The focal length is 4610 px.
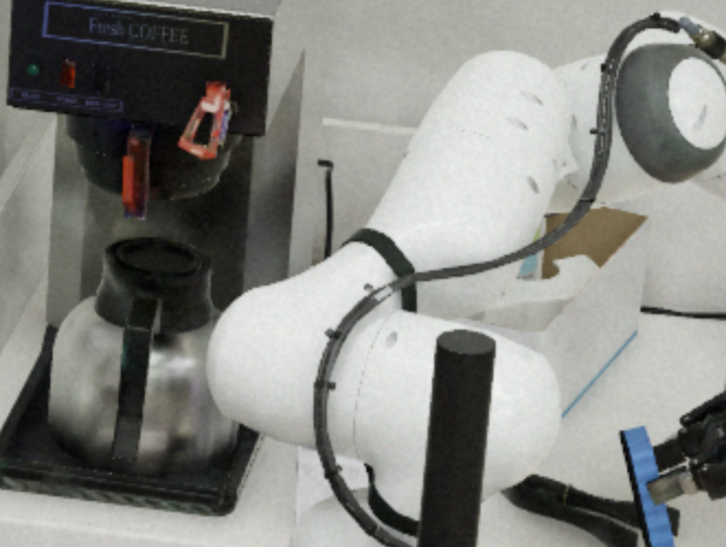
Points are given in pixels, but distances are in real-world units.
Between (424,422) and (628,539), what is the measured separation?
730 millimetres

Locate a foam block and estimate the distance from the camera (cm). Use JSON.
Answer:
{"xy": [661, 545], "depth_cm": 378.3}

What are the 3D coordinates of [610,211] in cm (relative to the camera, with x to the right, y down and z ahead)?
(23.0, -5.7, 428.8)

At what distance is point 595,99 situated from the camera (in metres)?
3.38

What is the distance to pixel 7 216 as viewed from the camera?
162.04 inches

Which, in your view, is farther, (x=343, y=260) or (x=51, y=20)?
(x=51, y=20)

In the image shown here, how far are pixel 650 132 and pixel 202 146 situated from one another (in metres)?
0.50

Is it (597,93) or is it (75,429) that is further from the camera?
(75,429)

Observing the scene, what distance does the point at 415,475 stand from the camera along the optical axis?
318.8 centimetres

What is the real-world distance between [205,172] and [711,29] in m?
0.55

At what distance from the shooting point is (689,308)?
438.2cm

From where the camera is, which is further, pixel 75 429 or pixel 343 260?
pixel 75 429

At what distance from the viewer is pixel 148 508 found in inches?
153.21

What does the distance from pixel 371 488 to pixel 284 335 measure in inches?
4.87

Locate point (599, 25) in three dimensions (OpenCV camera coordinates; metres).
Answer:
(0.221, -0.231, 4.306)

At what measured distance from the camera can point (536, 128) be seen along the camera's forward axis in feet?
10.90

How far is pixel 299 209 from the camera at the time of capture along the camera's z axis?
410.8cm

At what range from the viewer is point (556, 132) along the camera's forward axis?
3338 mm

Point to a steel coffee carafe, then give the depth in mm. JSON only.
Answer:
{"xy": [143, 372], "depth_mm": 3837}
